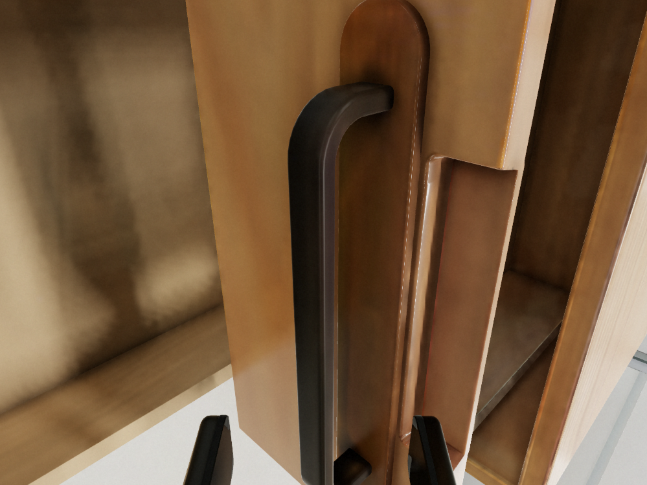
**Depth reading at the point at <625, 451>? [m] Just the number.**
1.074

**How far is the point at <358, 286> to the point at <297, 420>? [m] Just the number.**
0.114

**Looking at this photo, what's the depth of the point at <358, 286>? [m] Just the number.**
0.177

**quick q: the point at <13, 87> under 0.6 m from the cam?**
Yep.

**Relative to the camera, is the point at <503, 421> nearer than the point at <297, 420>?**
Nope.

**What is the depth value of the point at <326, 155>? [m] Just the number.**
0.125

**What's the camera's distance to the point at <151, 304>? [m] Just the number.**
0.356

